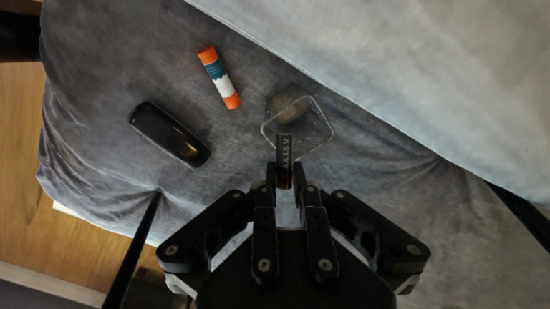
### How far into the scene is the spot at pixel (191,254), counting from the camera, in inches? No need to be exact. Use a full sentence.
The distance from the camera to the spot at pixel (191,254) is 4 in.

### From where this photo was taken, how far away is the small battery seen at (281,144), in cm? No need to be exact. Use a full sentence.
Measured from the camera, the small battery seen at (281,144) is 17 cm away.

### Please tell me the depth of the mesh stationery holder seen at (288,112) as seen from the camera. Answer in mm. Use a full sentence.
Seen from the camera, the mesh stationery holder seen at (288,112) lies at a depth of 422 mm.

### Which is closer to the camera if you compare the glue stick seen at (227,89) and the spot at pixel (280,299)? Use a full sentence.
Comparing how far the glue stick seen at (227,89) and the spot at pixel (280,299) are from the camera, the nearer is the spot at pixel (280,299).

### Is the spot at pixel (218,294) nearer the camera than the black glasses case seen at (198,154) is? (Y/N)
Y.

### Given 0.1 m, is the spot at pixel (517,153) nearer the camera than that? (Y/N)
N.

